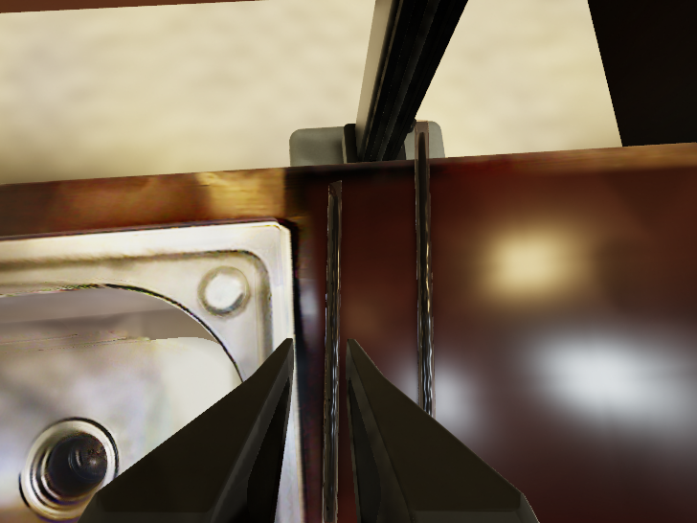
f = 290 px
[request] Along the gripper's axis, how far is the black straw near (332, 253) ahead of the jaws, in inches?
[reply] 3.2 inches.
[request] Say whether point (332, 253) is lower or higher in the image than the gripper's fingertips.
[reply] Higher.
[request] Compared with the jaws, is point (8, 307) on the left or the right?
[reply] Left.
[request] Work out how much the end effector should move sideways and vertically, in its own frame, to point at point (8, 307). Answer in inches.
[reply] 10.6 inches to the left; 2.2 inches down.
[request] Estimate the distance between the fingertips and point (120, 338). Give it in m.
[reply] 0.353 meters.
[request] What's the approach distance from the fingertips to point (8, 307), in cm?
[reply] 11.3 centimeters.
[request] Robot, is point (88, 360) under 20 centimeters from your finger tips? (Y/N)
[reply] N.
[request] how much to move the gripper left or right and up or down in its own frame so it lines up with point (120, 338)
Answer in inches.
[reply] 10.1 inches to the left; 6.1 inches down.
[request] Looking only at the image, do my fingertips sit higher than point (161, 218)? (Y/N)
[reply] N.
